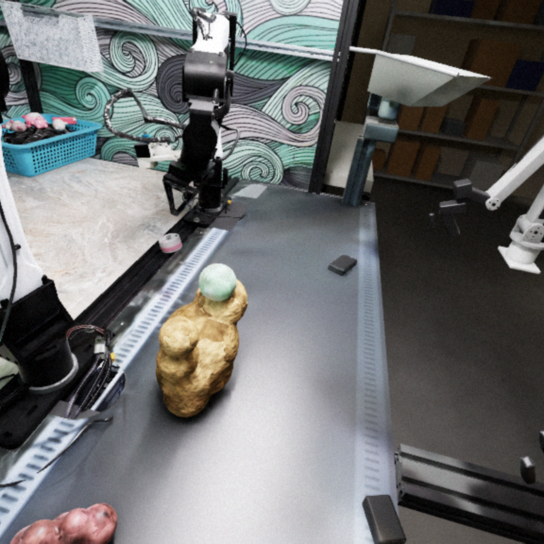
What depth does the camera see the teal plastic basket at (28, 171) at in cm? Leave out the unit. 105.0
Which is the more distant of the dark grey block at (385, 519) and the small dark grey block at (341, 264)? small dark grey block
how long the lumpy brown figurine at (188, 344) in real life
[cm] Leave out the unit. 19.2
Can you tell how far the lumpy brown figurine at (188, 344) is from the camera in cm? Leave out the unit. 37.9
